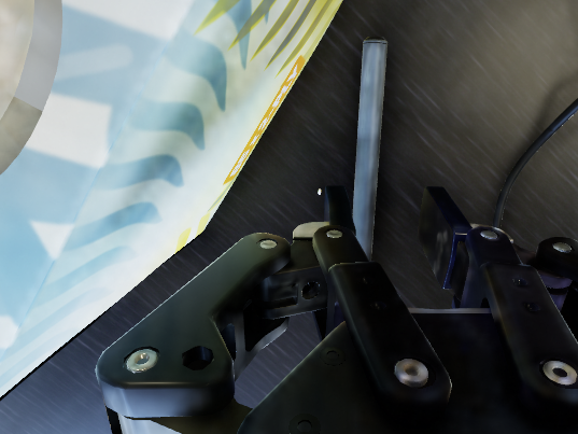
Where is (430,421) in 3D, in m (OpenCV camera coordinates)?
(0.022, 0.032, 0.069)

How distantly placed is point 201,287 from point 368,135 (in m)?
0.100

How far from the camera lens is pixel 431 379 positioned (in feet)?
0.232

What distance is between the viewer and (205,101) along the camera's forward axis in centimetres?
8.7

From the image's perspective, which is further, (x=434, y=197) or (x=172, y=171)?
(x=434, y=197)

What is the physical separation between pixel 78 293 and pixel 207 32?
5.3 cm

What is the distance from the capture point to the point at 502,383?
7.7cm

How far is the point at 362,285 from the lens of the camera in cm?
9.3

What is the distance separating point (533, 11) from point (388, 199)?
8.8 cm

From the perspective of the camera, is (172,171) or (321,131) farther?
(321,131)

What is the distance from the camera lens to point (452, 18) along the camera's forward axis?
16.9cm

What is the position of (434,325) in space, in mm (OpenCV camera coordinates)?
(31, 23, 92)

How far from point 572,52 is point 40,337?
193 mm

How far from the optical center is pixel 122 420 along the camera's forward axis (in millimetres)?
81

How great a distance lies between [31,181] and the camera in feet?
0.208

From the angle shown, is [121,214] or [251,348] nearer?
[121,214]

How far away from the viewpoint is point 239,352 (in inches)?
4.28

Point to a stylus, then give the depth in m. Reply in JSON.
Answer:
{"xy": [366, 135], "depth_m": 0.173}
